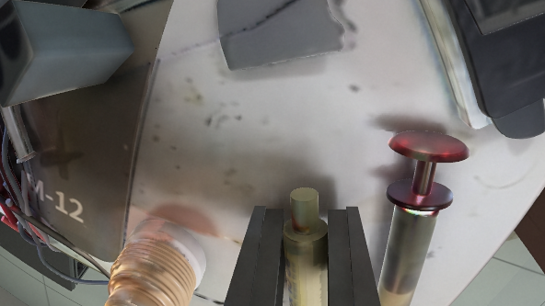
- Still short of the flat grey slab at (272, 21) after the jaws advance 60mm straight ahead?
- no
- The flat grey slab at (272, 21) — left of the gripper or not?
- yes
